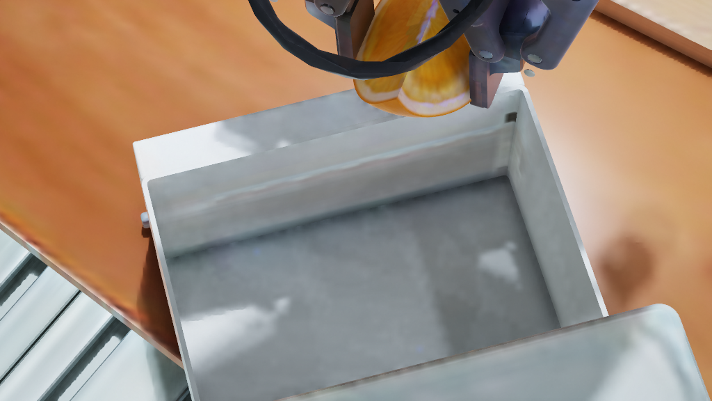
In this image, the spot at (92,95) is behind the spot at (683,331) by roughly two hundred forty-three millimetres.
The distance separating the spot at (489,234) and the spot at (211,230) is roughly one hundred sixteen millimetres.
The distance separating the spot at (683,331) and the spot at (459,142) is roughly one hundred ninety-seven millimetres.
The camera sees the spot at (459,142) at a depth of nine hundred forty-six millimetres.
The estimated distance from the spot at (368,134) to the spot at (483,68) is eighty millimetres.
